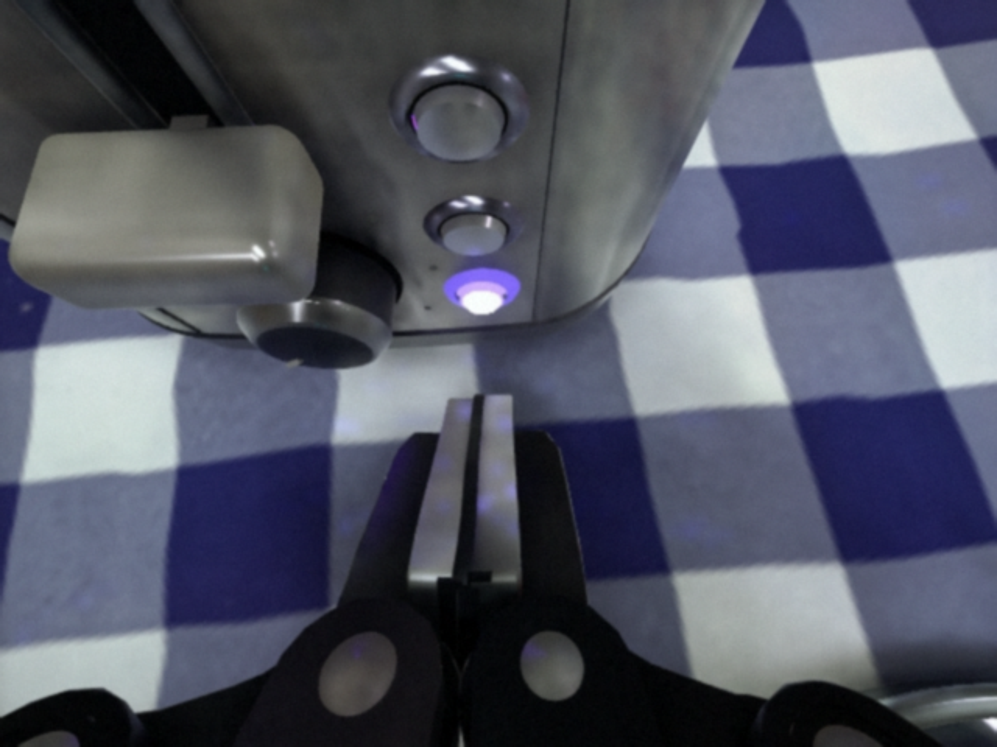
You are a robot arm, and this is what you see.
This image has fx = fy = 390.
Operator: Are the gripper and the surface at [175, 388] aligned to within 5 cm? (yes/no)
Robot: No.
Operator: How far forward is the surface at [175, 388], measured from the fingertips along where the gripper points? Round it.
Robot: 4 cm.
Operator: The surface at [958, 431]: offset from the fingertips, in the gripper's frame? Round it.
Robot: Right 13 cm, down 2 cm, forward 3 cm.
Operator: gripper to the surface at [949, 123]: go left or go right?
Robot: Right.
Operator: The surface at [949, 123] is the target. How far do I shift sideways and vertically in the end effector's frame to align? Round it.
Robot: Right 16 cm, up 6 cm.
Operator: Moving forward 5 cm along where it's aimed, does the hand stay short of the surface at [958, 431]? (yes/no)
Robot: No.
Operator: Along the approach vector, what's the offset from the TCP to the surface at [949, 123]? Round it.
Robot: 10 cm.
